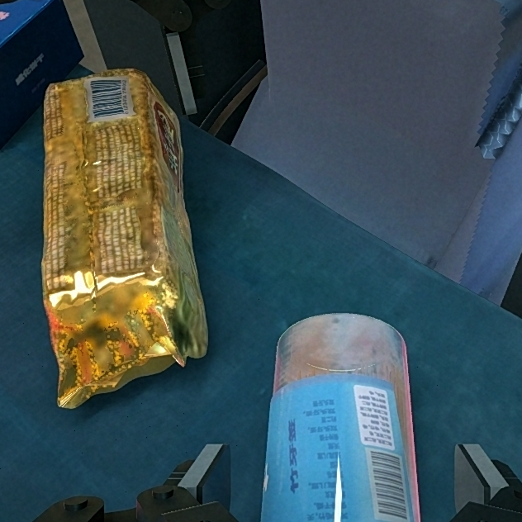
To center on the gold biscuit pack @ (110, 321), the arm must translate left.
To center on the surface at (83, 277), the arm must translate left.
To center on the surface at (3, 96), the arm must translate left.
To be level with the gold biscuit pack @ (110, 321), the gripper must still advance 39 millimeters.
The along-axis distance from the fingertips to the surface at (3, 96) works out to 150 millimeters.
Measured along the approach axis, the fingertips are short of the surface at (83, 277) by 36 millimeters.
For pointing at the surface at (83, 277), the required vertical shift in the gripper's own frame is up.
